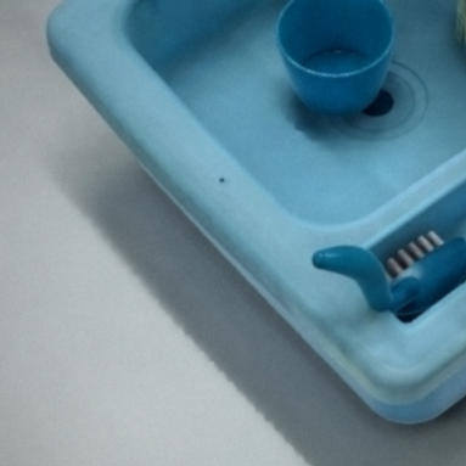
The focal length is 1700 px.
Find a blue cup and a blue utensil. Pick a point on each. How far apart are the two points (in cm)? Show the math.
Blue cup: at (342, 67), depth: about 85.8 cm
Blue utensil: at (445, 264), depth: about 73.4 cm
Gap across the image: about 10.9 cm
Depth gap = 85.8 - 73.4 = 12.4 cm
Total distance = sqrt(gap across the image^2 + depth gap^2) = sqrt(10.9^2 + 12.4^2) = 16.5 cm
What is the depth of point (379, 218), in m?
0.735
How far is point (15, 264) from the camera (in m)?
0.840
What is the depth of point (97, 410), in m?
0.795
